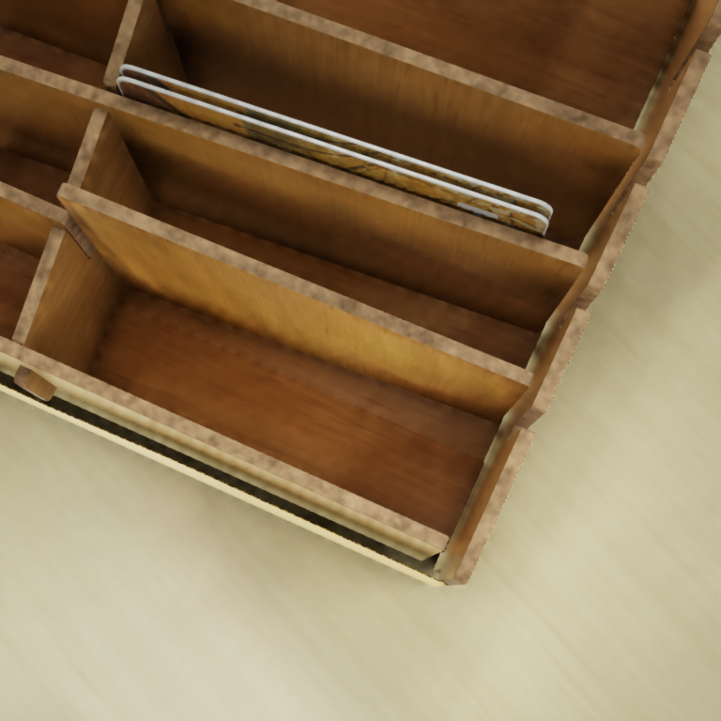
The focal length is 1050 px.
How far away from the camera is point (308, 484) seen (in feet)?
0.67

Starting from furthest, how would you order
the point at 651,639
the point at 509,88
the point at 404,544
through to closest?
the point at 651,639 → the point at 404,544 → the point at 509,88

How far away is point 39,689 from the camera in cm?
26.1

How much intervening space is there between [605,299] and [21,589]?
0.560 feet

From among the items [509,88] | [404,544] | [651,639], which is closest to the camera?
[509,88]

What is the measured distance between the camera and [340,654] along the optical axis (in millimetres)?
263

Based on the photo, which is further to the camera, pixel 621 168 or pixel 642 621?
pixel 642 621

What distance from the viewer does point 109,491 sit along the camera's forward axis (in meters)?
0.27

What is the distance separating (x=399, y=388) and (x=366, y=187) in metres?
0.06

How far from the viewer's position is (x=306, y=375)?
250 mm

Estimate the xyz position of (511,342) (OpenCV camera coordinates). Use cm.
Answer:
(3.5, -0.4, 24.2)

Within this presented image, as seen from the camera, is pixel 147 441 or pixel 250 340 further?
pixel 147 441

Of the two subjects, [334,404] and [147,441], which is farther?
[147,441]

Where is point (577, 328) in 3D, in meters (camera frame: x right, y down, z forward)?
(0.041, -0.006, 0.196)

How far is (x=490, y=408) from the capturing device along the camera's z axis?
9.11 inches

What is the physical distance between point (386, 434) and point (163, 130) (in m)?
0.09

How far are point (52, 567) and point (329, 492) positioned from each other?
99 millimetres

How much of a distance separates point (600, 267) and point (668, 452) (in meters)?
0.10

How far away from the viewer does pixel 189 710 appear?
260 mm

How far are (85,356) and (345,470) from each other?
0.222 feet

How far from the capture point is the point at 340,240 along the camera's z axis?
228 mm

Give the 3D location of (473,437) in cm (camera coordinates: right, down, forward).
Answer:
(2.7, 1.8, 24.6)

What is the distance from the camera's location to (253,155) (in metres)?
0.20
